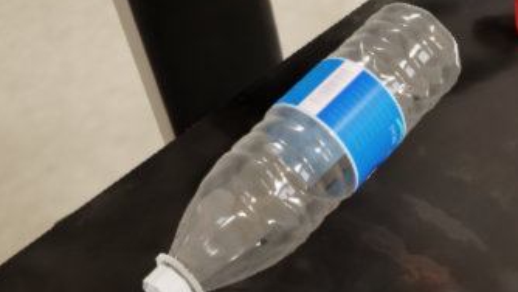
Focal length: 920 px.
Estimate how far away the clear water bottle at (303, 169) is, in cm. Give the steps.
Actual span ≈ 5.9 cm
Edges: (257, 123), (338, 204)
Span in the image = √((338 − 257)² + (204 − 123)²) = 115 px
Distance = focal length × actual span ÷ span in the image = 920 × 5.9 ÷ 115 = 47.2 cm
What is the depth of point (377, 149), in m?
0.49
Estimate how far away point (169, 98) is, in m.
1.01
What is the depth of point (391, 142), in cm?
49.5
